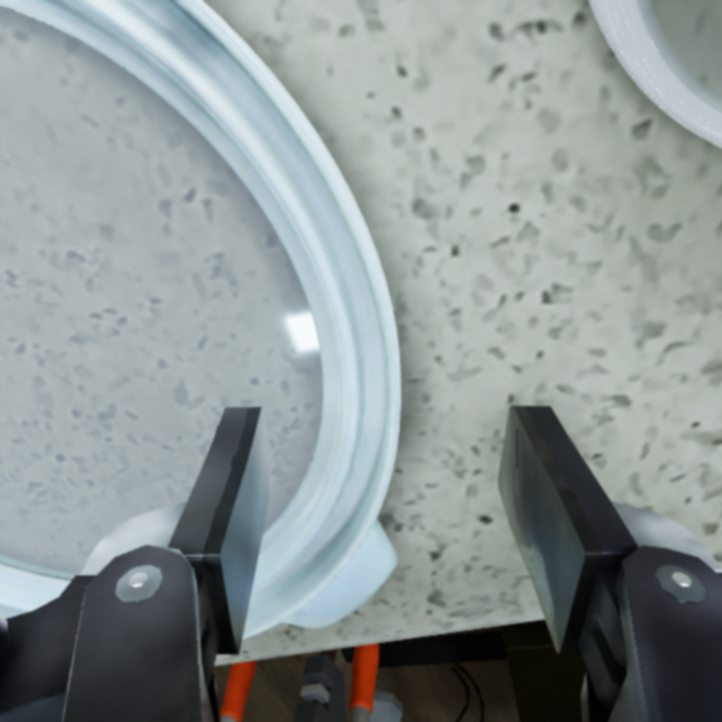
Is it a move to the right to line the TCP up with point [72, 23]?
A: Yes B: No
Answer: B
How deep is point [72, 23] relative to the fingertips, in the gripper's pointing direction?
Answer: 1.8cm.
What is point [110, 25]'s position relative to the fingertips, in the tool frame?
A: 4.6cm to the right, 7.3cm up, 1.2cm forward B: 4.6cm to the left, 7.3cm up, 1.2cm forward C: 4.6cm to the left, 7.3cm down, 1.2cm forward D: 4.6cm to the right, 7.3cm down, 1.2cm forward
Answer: B
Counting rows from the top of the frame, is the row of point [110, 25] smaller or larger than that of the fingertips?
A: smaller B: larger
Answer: A
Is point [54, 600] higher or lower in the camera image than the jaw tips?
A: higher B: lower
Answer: B
